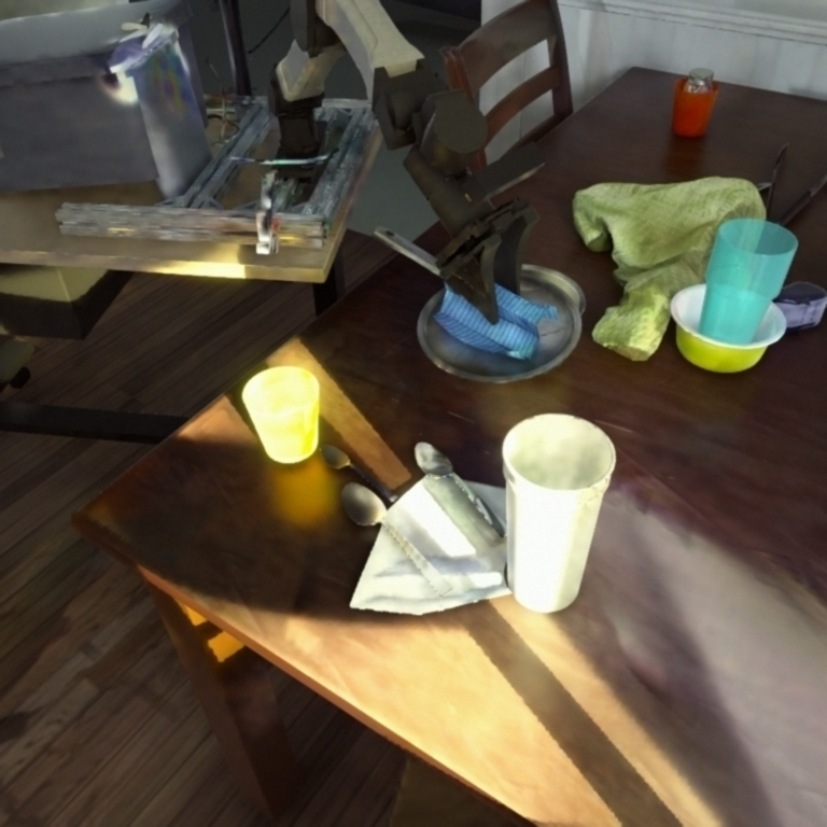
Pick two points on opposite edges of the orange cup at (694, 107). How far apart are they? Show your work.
True size ≈ 6.8 cm
Endpoints: (673, 105), (711, 110)
Size in pixels = √((711 - 673)² + (110 - 105)²) = 38 px
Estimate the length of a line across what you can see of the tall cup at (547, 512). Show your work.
True size ≈ 7.6 cm
Endpoints: (507, 512), (598, 512)
Size in pixels = 598 - 507 = 91 px
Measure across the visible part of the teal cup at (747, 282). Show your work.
True size ≈ 8.5 cm
Endpoints: (706, 268), (779, 293)
Size in pixels = √((779 - 706)² + (293 - 268)²) = 77 px
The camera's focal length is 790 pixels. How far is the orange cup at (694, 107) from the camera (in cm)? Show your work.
Distance from the camera = focal length × true size / size in pixels = 790 × 6.8 / 38 = 141.4 cm
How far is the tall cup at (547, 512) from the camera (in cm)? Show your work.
Distance from the camera = focal length × true size / size in pixels = 790 × 7.6 / 91 = 66.0 cm
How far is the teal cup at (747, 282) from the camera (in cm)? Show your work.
Distance from the camera = focal length × true size / size in pixels = 790 × 8.5 / 77 = 87.2 cm
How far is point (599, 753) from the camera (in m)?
0.65
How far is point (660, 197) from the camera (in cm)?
117.0
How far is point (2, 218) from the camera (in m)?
1.29
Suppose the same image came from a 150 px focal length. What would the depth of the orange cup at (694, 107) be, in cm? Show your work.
Distance from the camera = focal length × true size / size in pixels = 150 × 6.8 / 38 = 26.8 cm
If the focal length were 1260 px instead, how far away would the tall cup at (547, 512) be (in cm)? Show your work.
Distance from the camera = focal length × true size / size in pixels = 1260 × 7.6 / 91 = 105.2 cm
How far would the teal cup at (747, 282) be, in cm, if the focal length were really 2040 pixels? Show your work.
Distance from the camera = focal length × true size / size in pixels = 2040 × 8.5 / 77 = 225.2 cm
